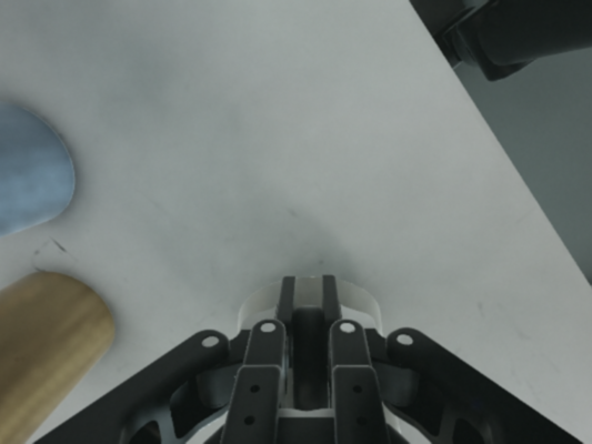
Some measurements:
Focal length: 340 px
- What's the z-distance of the surface at [542, 93] from the camera?
A) 373mm
B) 812mm
C) 551mm
D) 1196mm
- B)
- Does the surface at [380, 115] fall at a range of less than 110mm from the camera?
A) No
B) Yes
- A)
- How far does the camera sit from the surface at [428, 52]?
A) 180mm
B) 103mm
- A)
